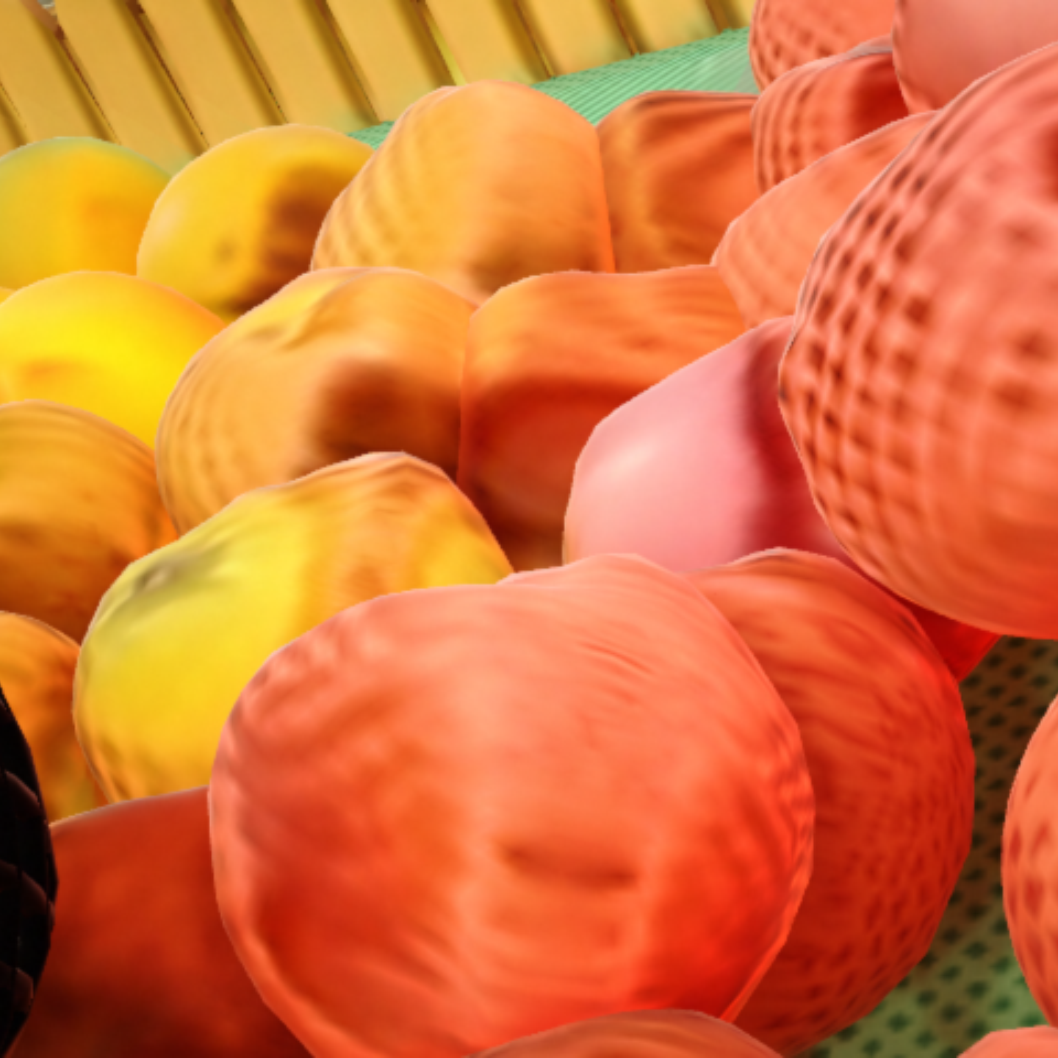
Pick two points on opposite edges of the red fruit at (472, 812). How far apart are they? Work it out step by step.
Real size: about 8.6 cm
Edges: (211, 847), (807, 769)
Apparent size = sqrt((807 - 211)^2 + (847 - 769)^2) = 601 px
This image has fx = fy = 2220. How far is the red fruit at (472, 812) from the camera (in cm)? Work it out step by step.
Distance from the camera = focal length * real size / apparent size = 2220 * 8.6 / 601 = 31.8 cm
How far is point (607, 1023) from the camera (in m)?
0.294
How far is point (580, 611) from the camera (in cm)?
31.2
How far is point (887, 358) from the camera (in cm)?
33.1
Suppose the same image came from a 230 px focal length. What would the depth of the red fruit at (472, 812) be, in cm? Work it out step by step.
Distance from the camera = focal length * real size / apparent size = 230 * 8.6 / 601 = 3.3 cm
